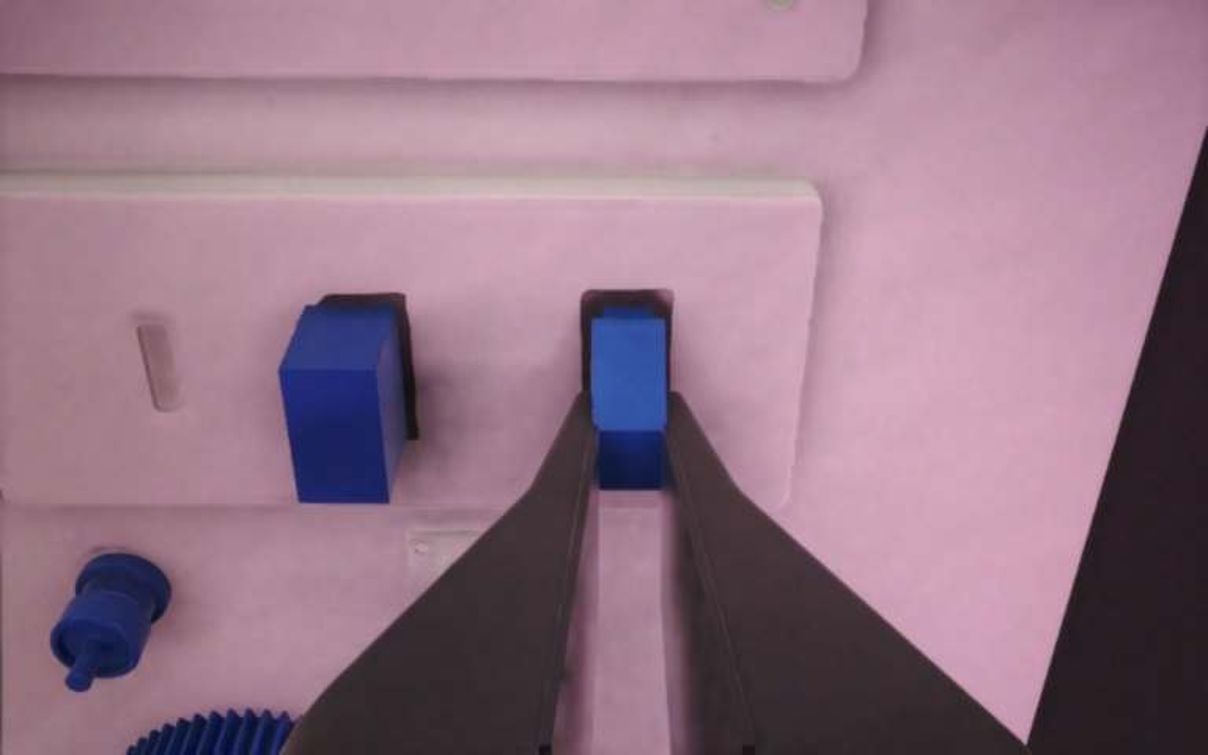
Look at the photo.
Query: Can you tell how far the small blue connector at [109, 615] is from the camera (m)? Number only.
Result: 0.180
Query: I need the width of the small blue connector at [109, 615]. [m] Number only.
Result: 0.013
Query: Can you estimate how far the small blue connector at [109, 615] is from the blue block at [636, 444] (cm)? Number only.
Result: 9.1
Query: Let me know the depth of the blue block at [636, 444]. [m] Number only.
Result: 0.146
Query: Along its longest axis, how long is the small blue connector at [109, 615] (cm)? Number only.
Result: 2.3
